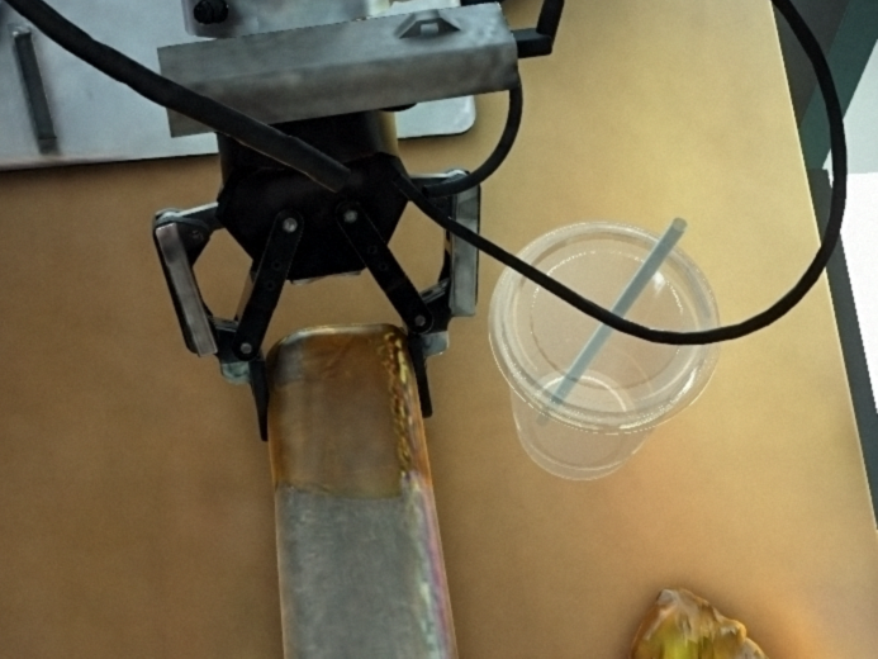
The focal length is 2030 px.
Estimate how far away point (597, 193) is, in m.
0.973
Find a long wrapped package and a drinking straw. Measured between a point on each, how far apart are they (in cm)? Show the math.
Long wrapped package: pixel (347, 515), depth ≈ 83.8 cm
Drinking straw: pixel (630, 290), depth ≈ 79.6 cm
Gap across the image ≈ 14.5 cm
Depth gap = 83.8 - 79.6 = 4.2 cm
Distance = √(gap across the image² + depth gap²) = √(14.5² + 4.2²) = 15.1 cm
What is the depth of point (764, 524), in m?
0.901
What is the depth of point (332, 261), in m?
0.864
